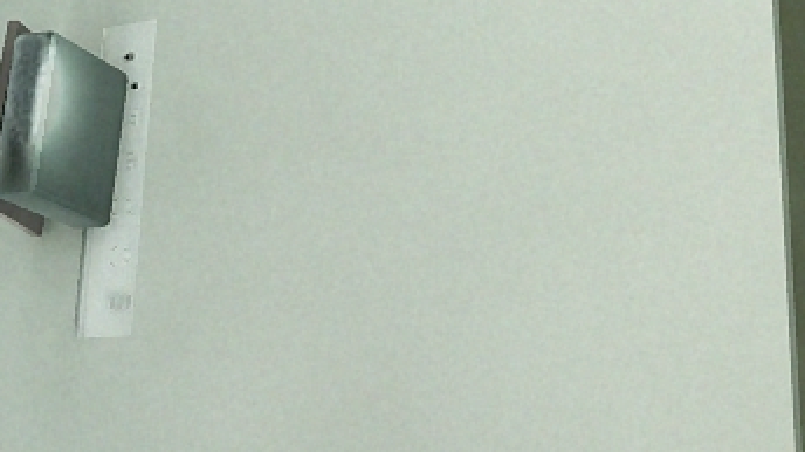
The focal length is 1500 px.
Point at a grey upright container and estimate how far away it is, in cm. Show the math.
Position in the image: (73, 186)
Edge pixels: (49, 217), (75, 44)
Size in pixels = √((75 − 49)² + (217 − 44)²) = 175 px
Physical size ≈ 16.0 cm
Distance = focal length × physical size ÷ size in pixels = 1500 × 16.0 ÷ 175 = 137.1 cm
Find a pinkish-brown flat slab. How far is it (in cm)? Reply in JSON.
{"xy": [31, 221], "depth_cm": 143.4}
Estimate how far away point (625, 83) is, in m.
1.204
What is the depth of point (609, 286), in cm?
115.5
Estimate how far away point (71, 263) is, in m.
1.428
